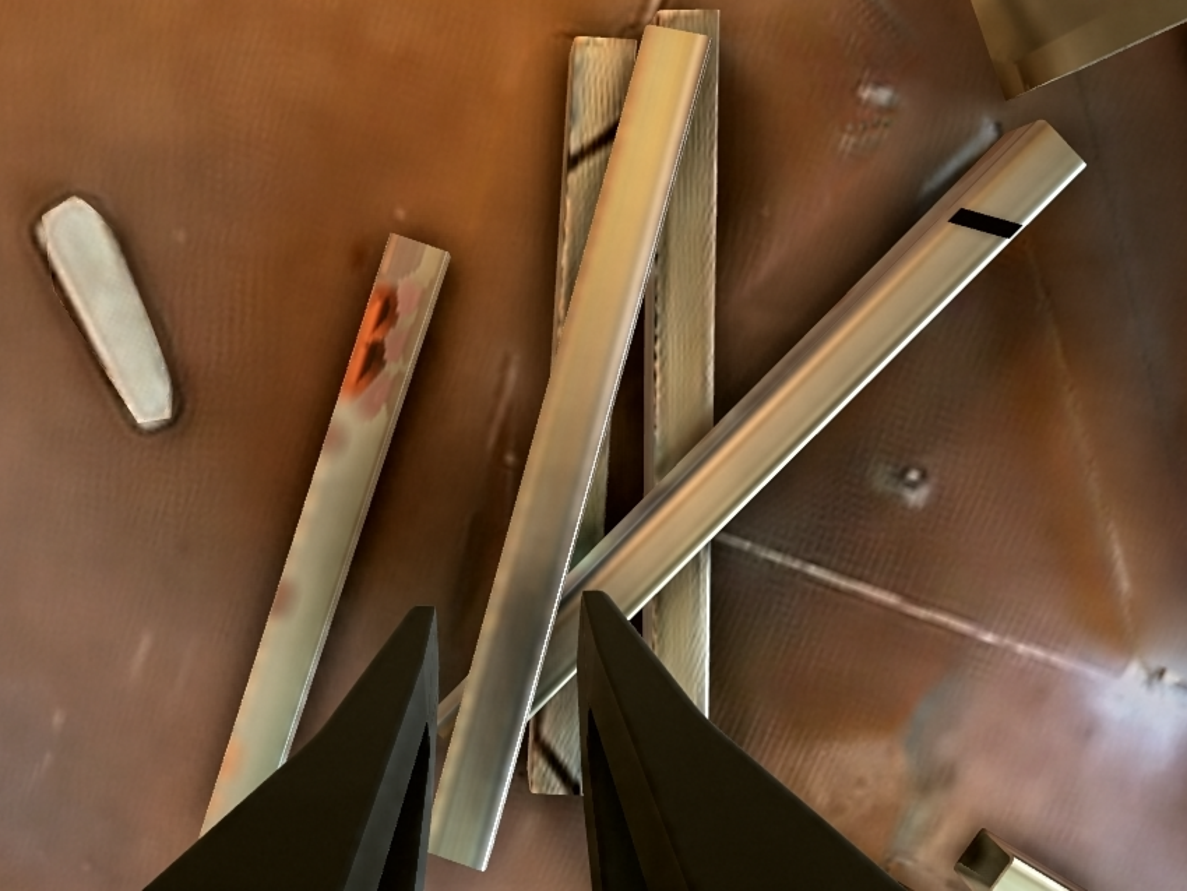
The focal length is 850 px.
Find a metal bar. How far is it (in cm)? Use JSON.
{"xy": [355, 415], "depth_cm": 16.9}
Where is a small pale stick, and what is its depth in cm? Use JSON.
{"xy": [85, 295], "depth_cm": 17.6}
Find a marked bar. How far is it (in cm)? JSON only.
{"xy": [817, 383], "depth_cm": 15.6}
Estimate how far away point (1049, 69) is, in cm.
15.9
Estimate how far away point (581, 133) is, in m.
0.163
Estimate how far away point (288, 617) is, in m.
0.174
